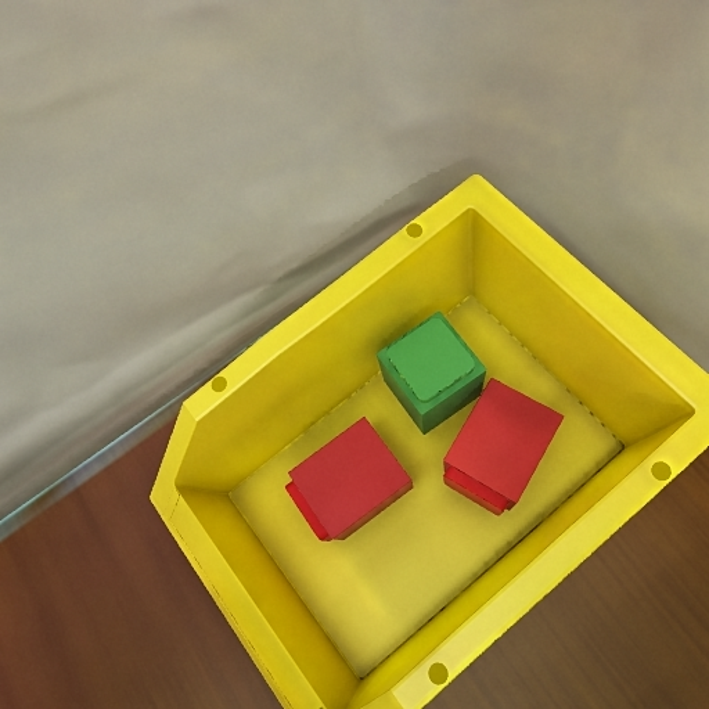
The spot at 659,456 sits 18.3 cm from the camera.
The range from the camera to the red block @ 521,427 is 23.5 cm.
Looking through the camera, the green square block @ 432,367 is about 23.6 cm away.
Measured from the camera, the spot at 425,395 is 23.3 cm away.
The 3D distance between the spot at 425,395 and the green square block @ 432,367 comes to 1.1 cm.
